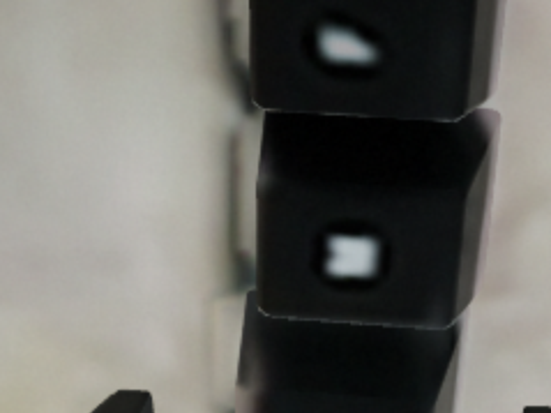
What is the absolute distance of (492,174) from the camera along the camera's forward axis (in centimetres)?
10.9

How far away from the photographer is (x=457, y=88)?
9.8cm

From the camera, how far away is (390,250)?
105mm

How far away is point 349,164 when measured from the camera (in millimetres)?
103

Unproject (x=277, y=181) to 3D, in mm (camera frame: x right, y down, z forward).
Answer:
(0, -2, 103)

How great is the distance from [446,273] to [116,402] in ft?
0.091

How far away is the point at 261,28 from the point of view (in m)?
0.097

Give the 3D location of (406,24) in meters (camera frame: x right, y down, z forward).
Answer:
(0.009, -0.012, 0.095)

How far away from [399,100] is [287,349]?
0.083 feet

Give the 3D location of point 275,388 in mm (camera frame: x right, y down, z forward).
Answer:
(0, 15, 111)

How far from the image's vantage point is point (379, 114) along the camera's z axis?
99mm

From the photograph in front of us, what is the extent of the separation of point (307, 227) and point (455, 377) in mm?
22

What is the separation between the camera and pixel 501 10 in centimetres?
10.1

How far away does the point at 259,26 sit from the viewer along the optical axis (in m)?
0.097

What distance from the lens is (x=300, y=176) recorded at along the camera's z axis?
103 mm
